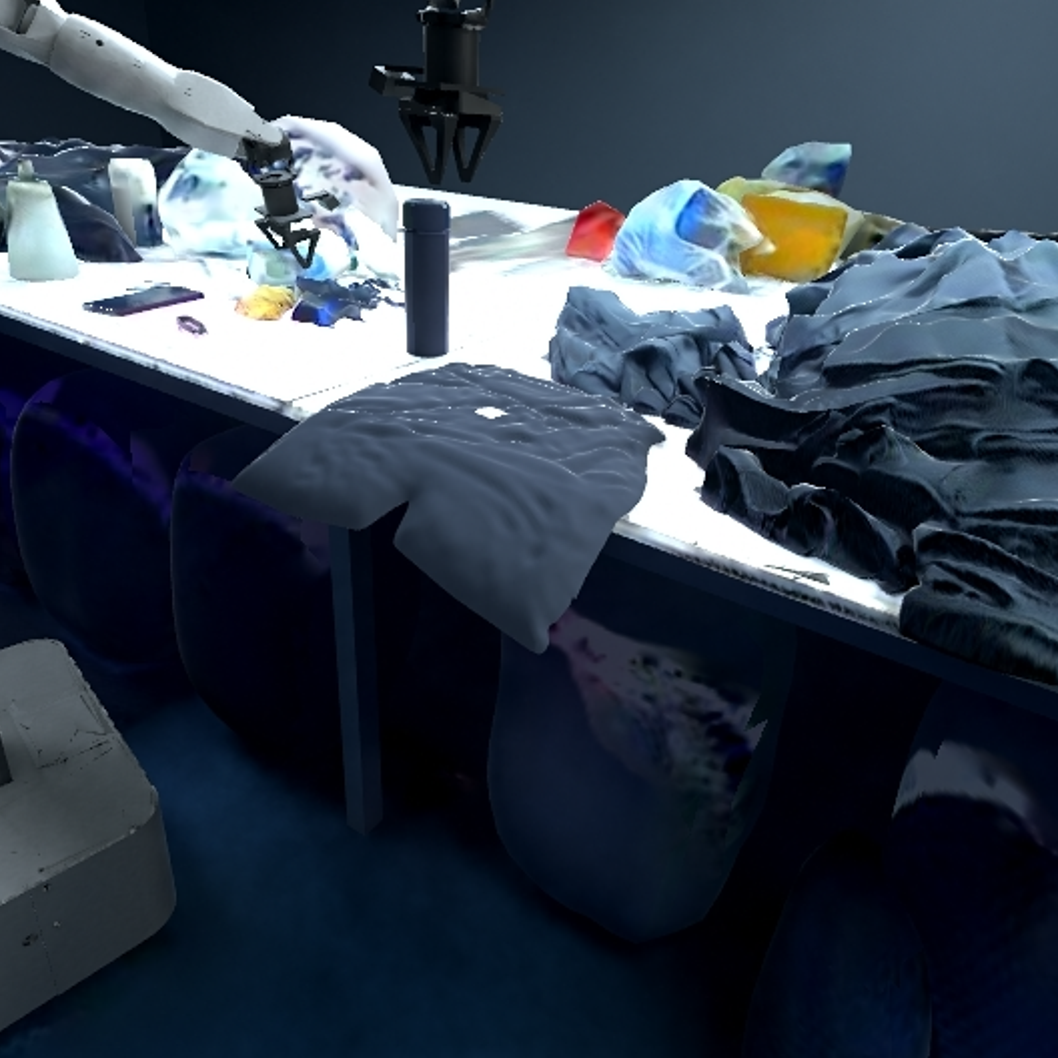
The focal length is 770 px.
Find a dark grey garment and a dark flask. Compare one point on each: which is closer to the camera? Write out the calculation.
Dark grey garment: at (523, 497), depth ≈ 72.7 cm
Dark flask: at (419, 235), depth ≈ 107.1 cm
Comparison: 72.7 < 107.1
Closer to the camera: dark grey garment
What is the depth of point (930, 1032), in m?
0.797
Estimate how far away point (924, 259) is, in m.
0.960
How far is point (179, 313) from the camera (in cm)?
125.4
